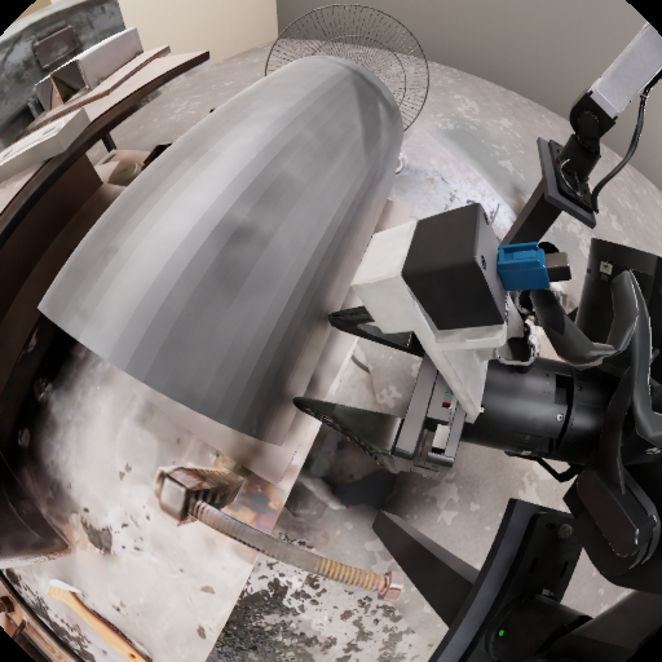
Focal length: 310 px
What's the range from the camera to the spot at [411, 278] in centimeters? 8.6 centimetres
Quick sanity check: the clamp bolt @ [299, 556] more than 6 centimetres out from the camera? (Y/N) Y
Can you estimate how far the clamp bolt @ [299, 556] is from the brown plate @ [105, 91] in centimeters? 36.7 centimetres
